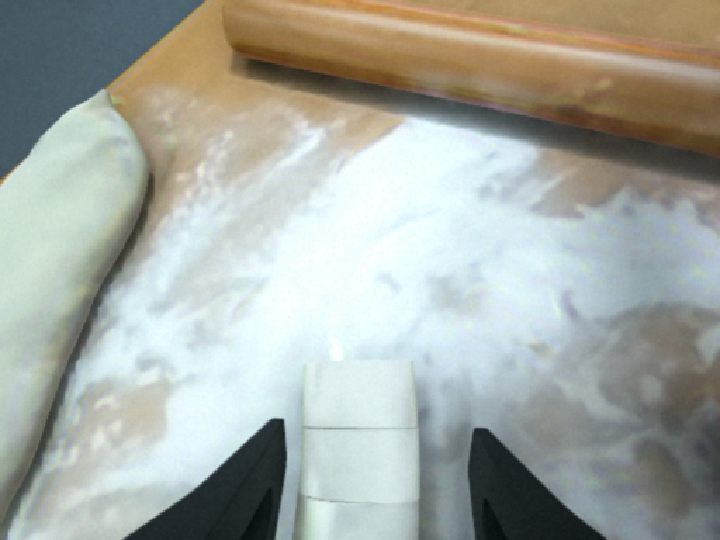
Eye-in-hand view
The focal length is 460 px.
straight-line distance pixel (706, 533) to the wooden rolling pin @ (556, 55) = 0.12 m
direct distance pixel (463, 440)–pixel (26, 303) = 0.13 m
pixel (706, 533)/the wooden rolling pin @ (556, 55) closer to camera = pixel (706, 533)
pixel (609, 44) z-depth = 0.12 m
pixel (488, 141) camera range = 0.15 m
pixel (543, 411) depth value = 0.12 m
